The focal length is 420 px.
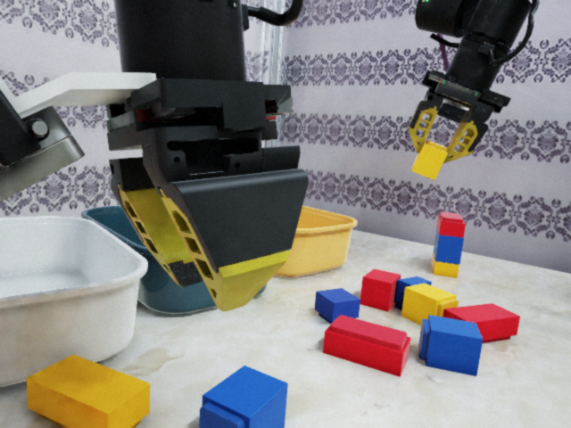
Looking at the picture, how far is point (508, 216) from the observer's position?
0.766m

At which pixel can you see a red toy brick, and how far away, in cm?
(381, 345), 32.2 cm

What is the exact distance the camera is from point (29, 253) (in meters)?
0.454

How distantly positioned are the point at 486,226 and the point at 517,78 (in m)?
0.271

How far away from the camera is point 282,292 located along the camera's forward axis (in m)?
0.474

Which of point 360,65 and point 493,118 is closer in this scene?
point 493,118

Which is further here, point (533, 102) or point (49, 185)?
point (533, 102)

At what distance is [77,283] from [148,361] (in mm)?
181

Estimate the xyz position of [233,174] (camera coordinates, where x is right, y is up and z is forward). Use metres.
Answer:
(-0.021, 0.016, 0.168)

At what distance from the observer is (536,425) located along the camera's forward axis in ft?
0.888

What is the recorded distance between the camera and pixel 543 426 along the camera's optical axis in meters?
0.270

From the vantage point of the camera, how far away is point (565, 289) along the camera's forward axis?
22.17 inches

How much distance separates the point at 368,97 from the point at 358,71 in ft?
0.203

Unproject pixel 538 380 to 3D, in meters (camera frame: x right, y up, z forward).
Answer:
(0.199, -0.131, 0.326)

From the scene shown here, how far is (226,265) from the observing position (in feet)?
0.534

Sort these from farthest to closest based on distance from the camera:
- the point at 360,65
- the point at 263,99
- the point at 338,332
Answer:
the point at 360,65 → the point at 338,332 → the point at 263,99

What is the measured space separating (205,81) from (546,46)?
2.514ft

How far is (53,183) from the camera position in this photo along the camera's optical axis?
0.648 m

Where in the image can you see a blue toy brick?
[457, 356]

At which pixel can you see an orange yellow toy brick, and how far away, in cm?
(83,382), 24.0 cm
